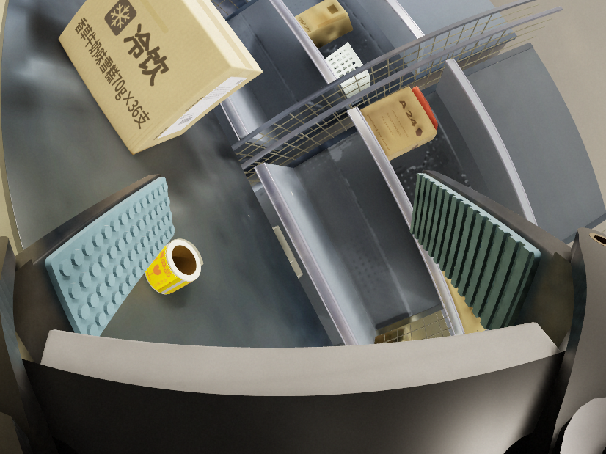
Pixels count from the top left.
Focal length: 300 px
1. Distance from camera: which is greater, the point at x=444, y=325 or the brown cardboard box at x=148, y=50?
The point at x=444, y=325
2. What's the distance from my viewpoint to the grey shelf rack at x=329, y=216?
1.074 m
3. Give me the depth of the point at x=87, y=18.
0.318 m
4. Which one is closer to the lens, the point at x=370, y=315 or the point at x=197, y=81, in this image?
The point at x=197, y=81
